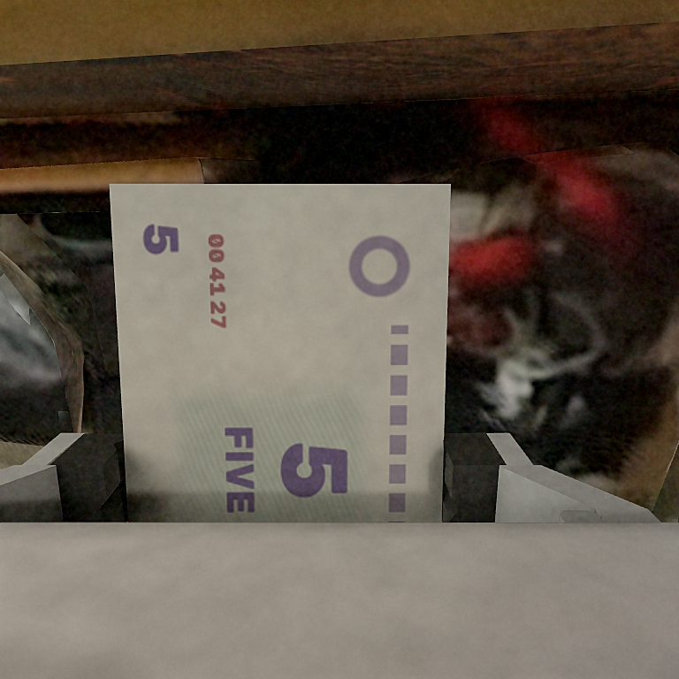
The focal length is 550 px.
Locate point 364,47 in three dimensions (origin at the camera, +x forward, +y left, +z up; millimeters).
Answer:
(118, -5, 62)

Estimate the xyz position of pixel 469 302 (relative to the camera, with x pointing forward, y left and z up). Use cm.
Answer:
(20.3, -4.7, 1.3)

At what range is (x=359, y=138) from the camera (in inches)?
8.46

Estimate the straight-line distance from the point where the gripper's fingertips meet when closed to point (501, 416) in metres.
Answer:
0.126

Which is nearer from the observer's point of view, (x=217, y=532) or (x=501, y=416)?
(x=217, y=532)

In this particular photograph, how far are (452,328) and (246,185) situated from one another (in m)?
0.126

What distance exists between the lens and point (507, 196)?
183mm

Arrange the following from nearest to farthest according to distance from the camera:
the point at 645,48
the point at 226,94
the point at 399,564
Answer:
the point at 399,564
the point at 645,48
the point at 226,94

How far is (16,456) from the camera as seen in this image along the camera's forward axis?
11.64 inches

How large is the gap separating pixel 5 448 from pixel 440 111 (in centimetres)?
27.4

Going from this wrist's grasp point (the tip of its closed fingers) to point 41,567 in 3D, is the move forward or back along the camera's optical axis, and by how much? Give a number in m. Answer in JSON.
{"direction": "back", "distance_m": 0.063}

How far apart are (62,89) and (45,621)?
165 mm

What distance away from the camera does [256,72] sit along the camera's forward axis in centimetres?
14.4

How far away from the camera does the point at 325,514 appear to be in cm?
11.1

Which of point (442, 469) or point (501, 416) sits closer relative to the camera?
point (442, 469)

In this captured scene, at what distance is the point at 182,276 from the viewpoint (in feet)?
0.342

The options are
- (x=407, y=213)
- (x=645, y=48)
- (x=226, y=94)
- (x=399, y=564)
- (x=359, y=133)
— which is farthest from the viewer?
(x=359, y=133)

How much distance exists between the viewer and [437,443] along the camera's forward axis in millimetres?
109

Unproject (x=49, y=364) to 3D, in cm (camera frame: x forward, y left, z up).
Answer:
(20.9, 11.0, -1.0)

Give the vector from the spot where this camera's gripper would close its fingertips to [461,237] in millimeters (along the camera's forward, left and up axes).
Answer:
(71, -53, 61)

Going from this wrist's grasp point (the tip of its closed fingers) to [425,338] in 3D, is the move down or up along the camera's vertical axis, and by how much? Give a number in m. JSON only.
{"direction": "up", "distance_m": 0.027}

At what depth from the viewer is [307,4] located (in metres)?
0.113

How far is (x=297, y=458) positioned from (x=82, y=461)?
39mm

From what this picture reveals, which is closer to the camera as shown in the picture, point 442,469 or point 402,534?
point 402,534

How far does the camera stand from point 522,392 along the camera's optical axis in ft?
0.689

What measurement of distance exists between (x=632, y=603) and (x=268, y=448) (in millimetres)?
71
